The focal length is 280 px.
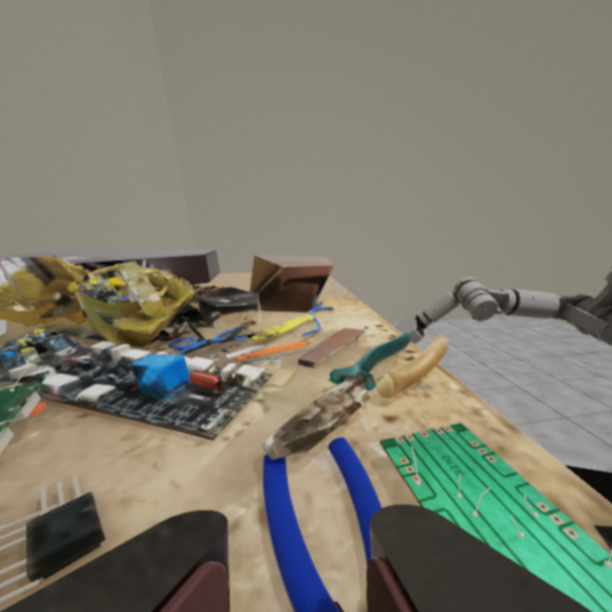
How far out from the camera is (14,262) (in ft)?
1.161

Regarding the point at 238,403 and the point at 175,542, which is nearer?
the point at 175,542

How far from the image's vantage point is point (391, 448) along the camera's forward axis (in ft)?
0.418

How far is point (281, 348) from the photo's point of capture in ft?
0.864

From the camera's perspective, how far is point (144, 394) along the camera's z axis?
0.203 metres

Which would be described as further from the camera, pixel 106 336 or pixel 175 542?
pixel 106 336

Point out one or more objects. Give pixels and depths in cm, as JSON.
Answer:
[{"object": "brown carton", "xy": [279, 291], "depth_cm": 38.4}, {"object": "black circuit board", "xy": [129, 384], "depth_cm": 21.8}, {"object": "black transistor", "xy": [50, 531], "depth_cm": 10.2}]

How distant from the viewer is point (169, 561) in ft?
0.184

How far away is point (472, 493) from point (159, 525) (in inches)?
4.49

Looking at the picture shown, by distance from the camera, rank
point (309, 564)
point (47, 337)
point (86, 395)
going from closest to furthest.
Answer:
point (309, 564) → point (86, 395) → point (47, 337)

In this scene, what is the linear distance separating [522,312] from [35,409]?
932 millimetres

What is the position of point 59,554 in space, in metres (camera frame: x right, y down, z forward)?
(-0.085, 0.089, 0.093)

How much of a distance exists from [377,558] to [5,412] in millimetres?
198

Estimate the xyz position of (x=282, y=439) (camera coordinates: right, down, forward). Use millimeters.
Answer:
(-10, 71, 134)

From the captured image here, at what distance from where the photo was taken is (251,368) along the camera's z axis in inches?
8.57

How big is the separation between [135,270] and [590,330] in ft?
3.164

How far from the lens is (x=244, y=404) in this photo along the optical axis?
0.601ft

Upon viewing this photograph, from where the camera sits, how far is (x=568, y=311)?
0.717m
